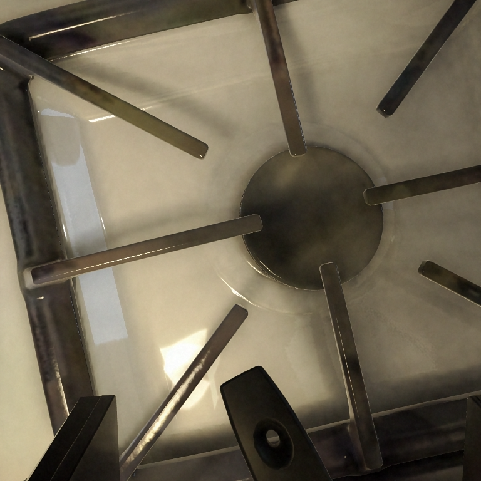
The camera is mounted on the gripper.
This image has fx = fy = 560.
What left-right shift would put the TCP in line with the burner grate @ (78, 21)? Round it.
left: 8 cm
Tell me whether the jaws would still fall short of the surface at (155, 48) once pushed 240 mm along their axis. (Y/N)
N
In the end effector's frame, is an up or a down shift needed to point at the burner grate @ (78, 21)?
up
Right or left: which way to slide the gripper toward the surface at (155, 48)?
left
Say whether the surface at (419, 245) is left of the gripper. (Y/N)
N
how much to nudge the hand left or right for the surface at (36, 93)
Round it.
left: 11 cm
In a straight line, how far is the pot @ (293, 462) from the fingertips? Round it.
6 cm
